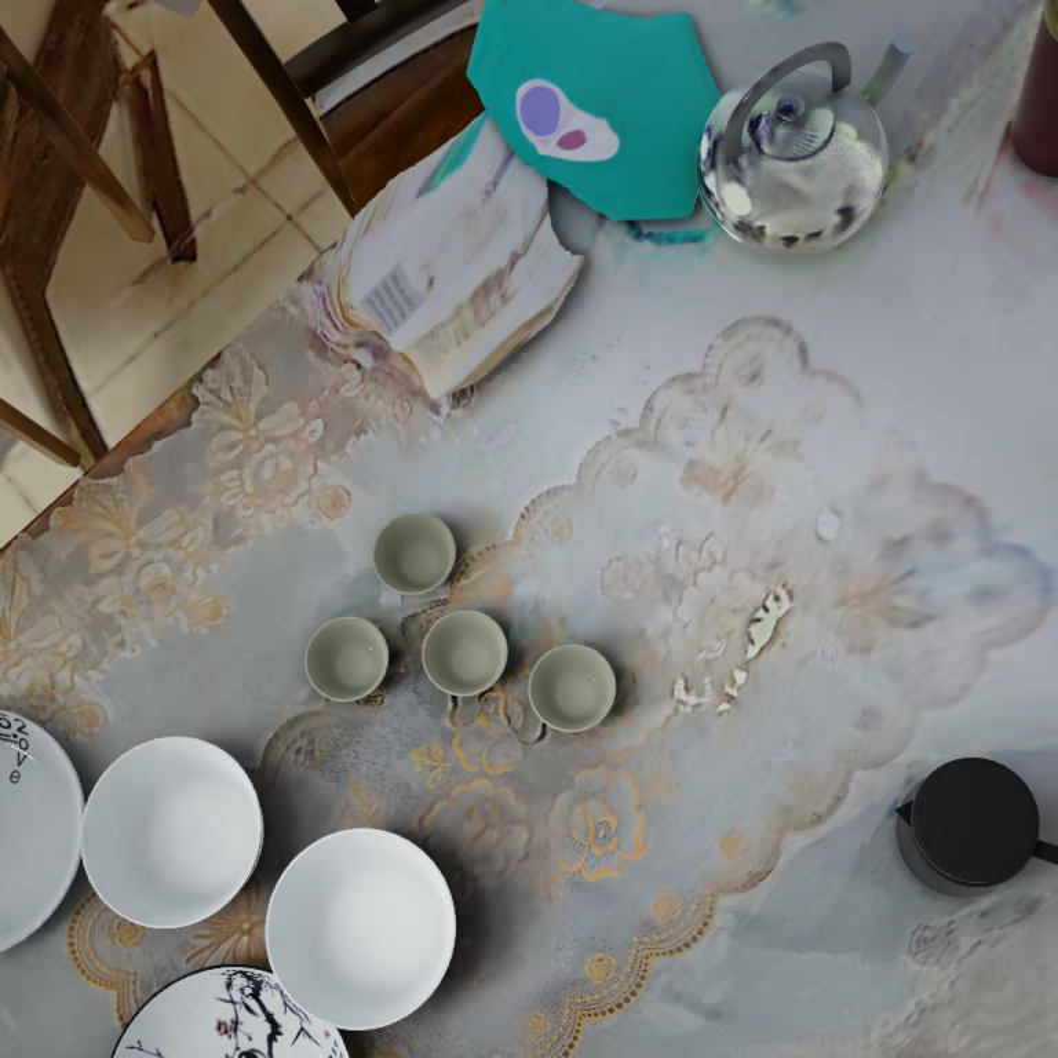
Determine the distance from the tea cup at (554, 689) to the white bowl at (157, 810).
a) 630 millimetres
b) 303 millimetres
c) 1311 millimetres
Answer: b
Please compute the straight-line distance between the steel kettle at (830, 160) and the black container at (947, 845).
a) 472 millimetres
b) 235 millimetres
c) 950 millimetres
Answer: a
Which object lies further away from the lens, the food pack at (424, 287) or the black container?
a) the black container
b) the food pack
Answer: b
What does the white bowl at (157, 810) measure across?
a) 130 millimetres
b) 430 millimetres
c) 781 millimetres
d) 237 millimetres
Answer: a
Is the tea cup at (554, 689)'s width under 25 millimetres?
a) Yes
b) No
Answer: b
